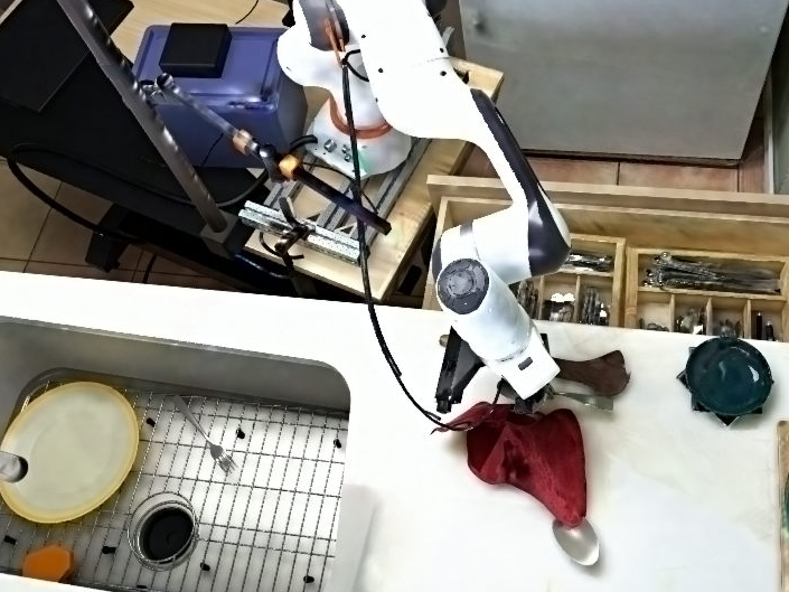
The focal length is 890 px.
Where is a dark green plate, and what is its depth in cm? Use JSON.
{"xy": [740, 372], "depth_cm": 136.9}
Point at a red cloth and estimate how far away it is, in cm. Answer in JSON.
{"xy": [548, 462], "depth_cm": 130.9}
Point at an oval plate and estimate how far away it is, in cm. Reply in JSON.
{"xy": [62, 440], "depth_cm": 164.9}
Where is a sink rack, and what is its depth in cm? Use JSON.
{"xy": [203, 564], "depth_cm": 152.6}
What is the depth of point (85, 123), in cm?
198.1
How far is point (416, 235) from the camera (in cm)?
179.8
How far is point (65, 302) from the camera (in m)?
1.548
